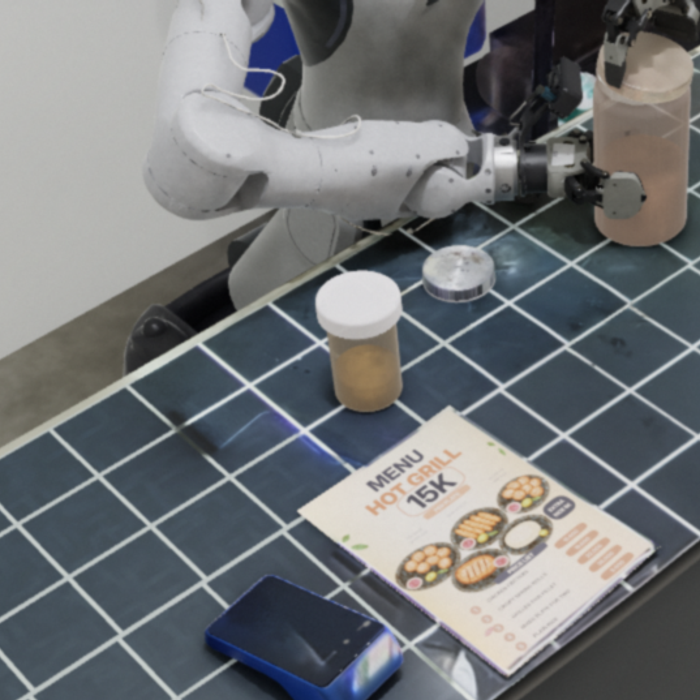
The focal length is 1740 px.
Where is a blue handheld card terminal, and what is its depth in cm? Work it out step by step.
Pixel: (365, 653)
Endpoints: (278, 683), (333, 602)
Size in the image = sqrt((333 - 278)^2 + (683 - 602)^2) = 98 px
Actual size: about 9.3 cm
Depth = focal length * actual size / size in the image = 1740 * 9.3 / 98 = 165.1 cm
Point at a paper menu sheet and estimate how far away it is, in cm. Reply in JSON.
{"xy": [485, 558], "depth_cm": 170.7}
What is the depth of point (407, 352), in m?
1.933
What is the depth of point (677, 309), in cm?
195.8
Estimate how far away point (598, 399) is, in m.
1.861
